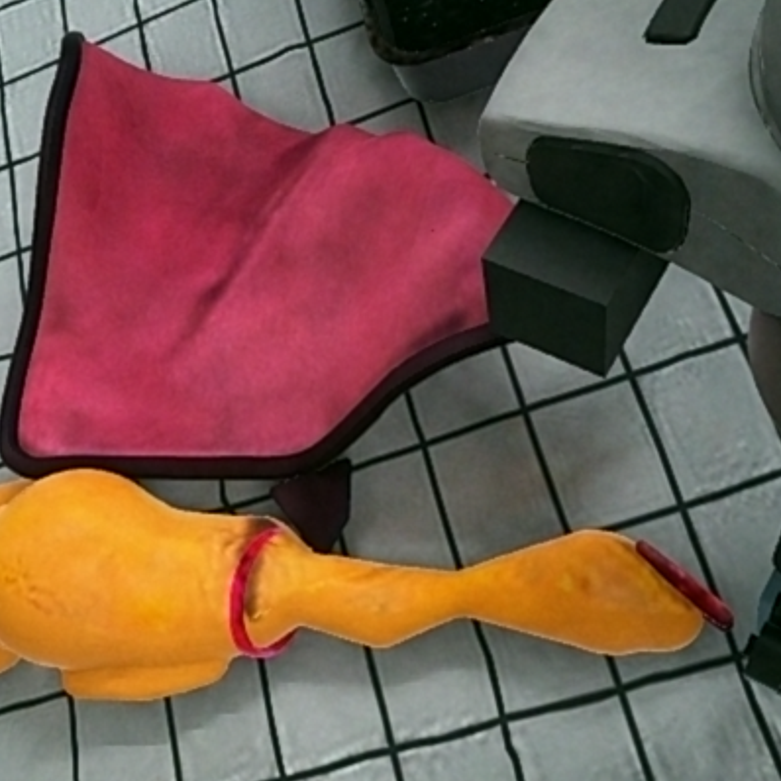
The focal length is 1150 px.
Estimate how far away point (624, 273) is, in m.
0.207
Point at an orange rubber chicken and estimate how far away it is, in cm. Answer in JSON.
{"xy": [85, 544], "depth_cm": 38.1}
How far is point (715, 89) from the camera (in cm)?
18.4
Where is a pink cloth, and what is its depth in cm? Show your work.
Pixel: (191, 248)
Opposite edges: (213, 480), (303, 131)
Span in the image = sqrt((303 - 213)**2 + (480 - 131)**2) = 360 px
Actual span ~ 14.1 cm
Depth = focal length * actual span / span in the image = 1150 * 14.1 / 360 = 45.0 cm
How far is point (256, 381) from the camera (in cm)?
41.7
